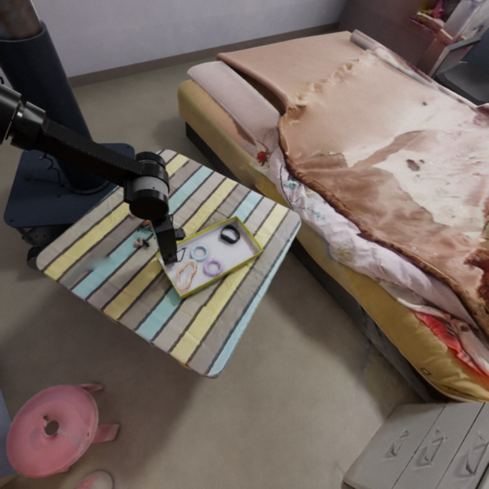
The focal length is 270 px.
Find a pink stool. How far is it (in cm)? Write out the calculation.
Location: (41, 460)
Endpoints: (43, 390), (72, 463)
Size in pixels = √((72 − 43)² + (463 − 390)²) = 79 px
Physical size ≈ 22.5 cm
Depth = focal length × physical size ÷ size in pixels = 270 × 22.5 ÷ 79 = 76.9 cm
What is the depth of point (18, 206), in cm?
109.9
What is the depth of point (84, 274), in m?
0.75
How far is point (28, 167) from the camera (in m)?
1.21
